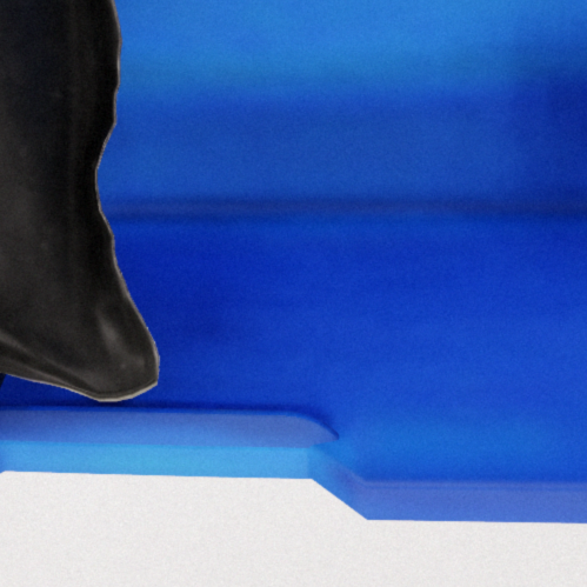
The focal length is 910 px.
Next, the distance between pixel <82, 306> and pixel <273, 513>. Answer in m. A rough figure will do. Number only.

0.16

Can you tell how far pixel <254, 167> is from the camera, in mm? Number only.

227

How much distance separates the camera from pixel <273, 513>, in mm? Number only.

299

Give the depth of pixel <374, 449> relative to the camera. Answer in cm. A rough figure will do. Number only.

18

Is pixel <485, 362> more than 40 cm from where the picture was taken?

no

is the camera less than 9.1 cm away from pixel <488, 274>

no

